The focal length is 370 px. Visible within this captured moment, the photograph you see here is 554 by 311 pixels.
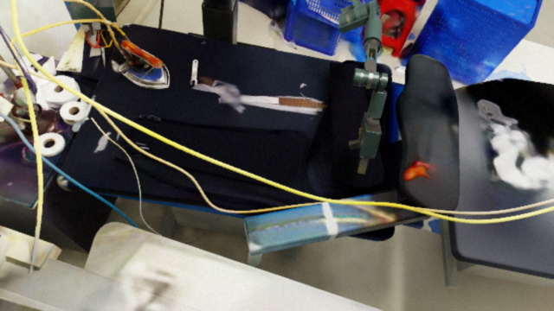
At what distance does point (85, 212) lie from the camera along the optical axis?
1.60 metres

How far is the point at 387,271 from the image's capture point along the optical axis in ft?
6.44

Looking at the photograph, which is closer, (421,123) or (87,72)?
(421,123)

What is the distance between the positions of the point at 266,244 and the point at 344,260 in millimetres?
966

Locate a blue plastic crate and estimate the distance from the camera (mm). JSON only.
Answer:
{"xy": [307, 34], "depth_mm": 2590}

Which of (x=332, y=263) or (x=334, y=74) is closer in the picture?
(x=334, y=74)

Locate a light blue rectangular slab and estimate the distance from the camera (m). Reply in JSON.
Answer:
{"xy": [266, 231], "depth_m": 1.146}

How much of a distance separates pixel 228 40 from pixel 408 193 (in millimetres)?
1080

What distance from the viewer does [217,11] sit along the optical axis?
1.61 meters

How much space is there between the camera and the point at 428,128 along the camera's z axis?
1299 millimetres

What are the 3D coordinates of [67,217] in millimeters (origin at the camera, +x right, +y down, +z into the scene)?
(-822, 242, 1464)

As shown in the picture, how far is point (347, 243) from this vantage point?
6.602ft

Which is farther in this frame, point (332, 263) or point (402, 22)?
point (402, 22)

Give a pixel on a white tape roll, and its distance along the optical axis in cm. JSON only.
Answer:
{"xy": [69, 108], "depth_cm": 137.1}

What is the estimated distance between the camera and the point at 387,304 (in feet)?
6.17

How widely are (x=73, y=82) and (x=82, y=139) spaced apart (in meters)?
0.28

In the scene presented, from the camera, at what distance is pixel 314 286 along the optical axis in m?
1.88

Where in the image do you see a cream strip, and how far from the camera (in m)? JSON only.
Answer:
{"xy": [74, 54], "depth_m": 1.495}

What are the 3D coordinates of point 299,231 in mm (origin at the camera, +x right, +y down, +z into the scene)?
(71, 236, 1153)

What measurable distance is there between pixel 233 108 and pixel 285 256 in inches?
33.57

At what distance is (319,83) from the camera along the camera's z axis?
1559mm
